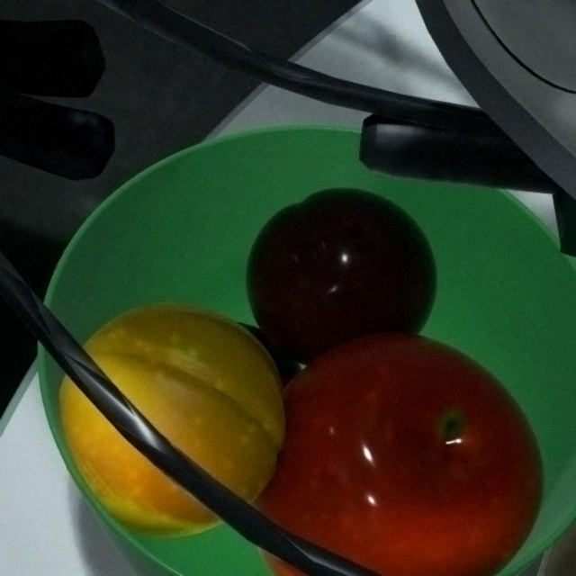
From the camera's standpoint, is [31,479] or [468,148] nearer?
[468,148]

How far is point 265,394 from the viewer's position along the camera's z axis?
22.35 inches

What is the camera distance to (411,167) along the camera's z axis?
371 millimetres

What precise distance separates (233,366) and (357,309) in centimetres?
5.3

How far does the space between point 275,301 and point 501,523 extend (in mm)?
90

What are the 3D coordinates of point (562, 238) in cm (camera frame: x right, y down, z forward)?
(4.5, -0.8, 36.5)

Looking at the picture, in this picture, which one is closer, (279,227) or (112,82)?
(279,227)

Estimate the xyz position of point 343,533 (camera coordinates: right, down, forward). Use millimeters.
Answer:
(14, 63, 567)

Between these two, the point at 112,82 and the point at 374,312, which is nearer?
the point at 374,312

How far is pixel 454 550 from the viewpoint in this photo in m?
0.567

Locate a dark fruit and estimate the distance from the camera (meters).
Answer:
[295, 292], 0.605 meters

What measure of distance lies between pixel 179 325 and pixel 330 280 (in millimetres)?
53

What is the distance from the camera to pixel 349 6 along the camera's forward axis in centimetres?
173.3

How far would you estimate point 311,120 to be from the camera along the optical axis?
73.1 centimetres

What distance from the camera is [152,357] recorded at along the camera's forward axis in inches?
22.21

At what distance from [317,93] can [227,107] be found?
130.7 centimetres

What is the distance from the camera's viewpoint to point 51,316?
0.359 meters

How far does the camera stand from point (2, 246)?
1.583m
